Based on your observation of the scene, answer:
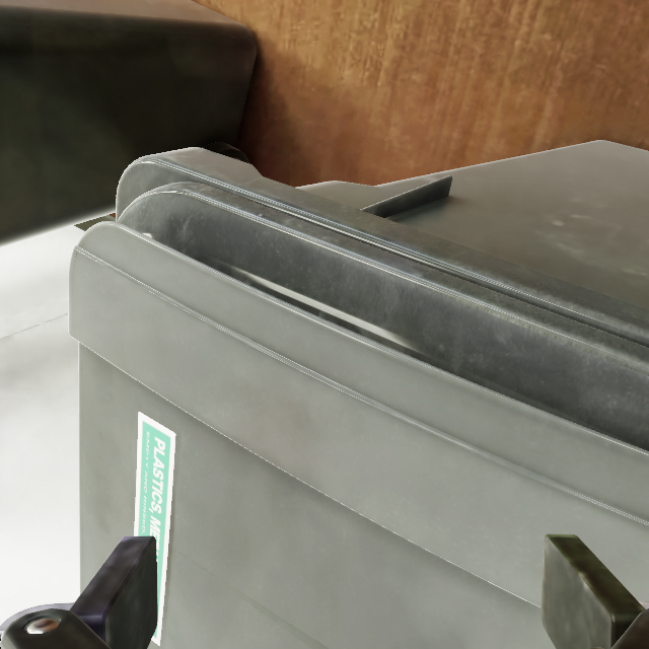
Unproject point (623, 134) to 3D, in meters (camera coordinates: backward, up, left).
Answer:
(-1.042, 0.290, -0.455)

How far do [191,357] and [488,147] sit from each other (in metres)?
0.935

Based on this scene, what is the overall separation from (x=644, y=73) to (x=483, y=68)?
246 mm

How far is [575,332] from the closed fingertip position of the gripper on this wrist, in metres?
0.164

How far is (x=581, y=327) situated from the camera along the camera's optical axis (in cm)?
28.8

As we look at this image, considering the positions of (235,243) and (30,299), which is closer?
(235,243)

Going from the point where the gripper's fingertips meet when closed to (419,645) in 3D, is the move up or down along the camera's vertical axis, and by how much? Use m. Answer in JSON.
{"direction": "down", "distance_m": 0.109}

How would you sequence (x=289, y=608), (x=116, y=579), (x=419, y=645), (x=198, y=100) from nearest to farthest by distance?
(x=116, y=579) < (x=419, y=645) < (x=289, y=608) < (x=198, y=100)

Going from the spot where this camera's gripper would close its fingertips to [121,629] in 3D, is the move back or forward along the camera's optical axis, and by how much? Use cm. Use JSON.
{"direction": "back", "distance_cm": 4.1}

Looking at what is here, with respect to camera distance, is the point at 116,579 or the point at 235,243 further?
the point at 235,243

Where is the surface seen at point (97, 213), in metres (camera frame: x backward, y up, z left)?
(-1.193, 0.194, 0.396)

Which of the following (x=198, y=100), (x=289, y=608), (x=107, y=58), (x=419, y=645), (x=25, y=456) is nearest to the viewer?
(x=419, y=645)

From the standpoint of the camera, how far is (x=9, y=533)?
832 millimetres

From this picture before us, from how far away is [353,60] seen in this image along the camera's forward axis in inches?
48.80

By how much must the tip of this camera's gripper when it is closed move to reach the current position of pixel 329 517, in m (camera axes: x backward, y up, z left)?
(-0.187, -0.044, 0.003)

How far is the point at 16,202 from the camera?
40.49 inches

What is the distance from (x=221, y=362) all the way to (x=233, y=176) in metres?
0.116

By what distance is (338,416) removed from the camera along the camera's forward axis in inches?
11.99

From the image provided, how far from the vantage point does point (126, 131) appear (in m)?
1.145

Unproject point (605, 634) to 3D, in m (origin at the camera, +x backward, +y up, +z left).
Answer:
(-0.118, -0.053, -0.049)

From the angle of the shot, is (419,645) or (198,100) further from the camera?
(198,100)

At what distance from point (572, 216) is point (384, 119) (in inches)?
30.52

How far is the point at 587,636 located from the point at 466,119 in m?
1.131

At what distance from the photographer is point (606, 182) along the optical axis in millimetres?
702

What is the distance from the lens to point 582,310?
11.64 inches

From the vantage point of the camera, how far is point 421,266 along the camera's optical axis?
0.323m

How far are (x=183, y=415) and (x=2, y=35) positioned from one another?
72.8 cm
